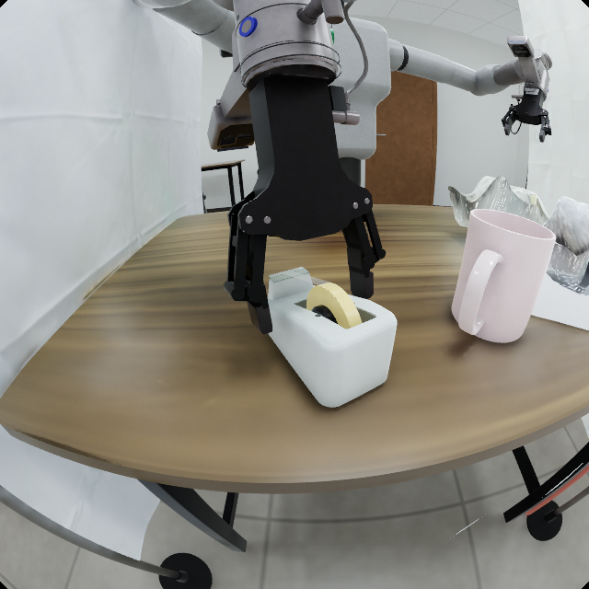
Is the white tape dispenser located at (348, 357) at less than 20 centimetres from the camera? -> yes
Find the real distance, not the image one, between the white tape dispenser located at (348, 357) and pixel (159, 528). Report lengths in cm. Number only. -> 92.2
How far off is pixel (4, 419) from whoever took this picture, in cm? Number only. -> 13.1
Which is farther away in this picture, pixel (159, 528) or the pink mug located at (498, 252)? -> pixel (159, 528)
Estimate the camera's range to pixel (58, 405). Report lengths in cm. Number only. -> 15.6
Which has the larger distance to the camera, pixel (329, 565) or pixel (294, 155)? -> pixel (329, 565)
